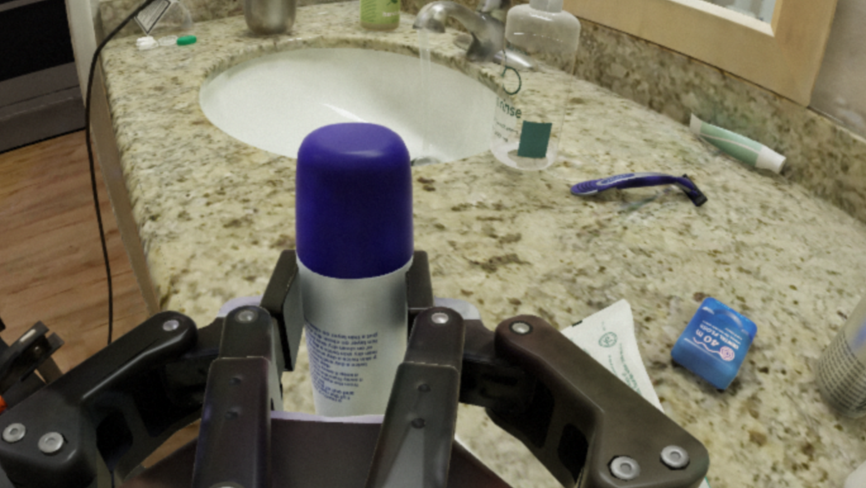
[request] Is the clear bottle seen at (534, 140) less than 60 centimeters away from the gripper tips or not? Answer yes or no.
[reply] yes
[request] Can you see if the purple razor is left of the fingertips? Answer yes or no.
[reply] no
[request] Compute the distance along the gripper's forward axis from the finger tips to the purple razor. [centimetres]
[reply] about 19.8 centimeters
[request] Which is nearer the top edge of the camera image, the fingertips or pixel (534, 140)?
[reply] pixel (534, 140)
